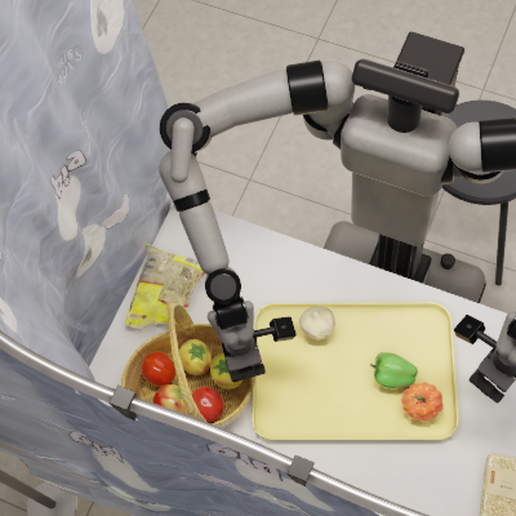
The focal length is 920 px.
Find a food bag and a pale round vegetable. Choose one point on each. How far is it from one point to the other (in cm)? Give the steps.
Food bag: at (163, 280), depth ~ 199.0 cm
Pale round vegetable: at (311, 323), depth ~ 192.3 cm
Offset in the image plane ~ 33.3 cm
Depth offset = 199.0 - 192.3 = 6.7 cm
Distance = sqrt(offset in the image plane**2 + depth offset**2) = sqrt(33.3**2 + 6.7**2) = 34.0 cm
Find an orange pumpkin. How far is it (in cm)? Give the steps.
Location: (416, 396)
Edges: (408, 388), (437, 416)
Apparent size = sqrt((437 - 408)**2 + (416 - 388)**2) = 40 px
Physical size ~ 8.0 cm
Depth = focal length * physical size / apparent size = 920 * 8.0 / 40 = 184.0 cm
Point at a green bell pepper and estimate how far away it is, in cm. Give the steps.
Location: (390, 372)
Edges: (375, 363), (413, 382)
Apparent size = sqrt((413 - 375)**2 + (382 - 363)**2) = 42 px
Physical size ~ 8.8 cm
Depth = focal length * physical size / apparent size = 920 * 8.8 / 42 = 192.8 cm
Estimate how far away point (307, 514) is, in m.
1.20
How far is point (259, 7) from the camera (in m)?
3.28
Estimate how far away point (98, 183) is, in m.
1.77
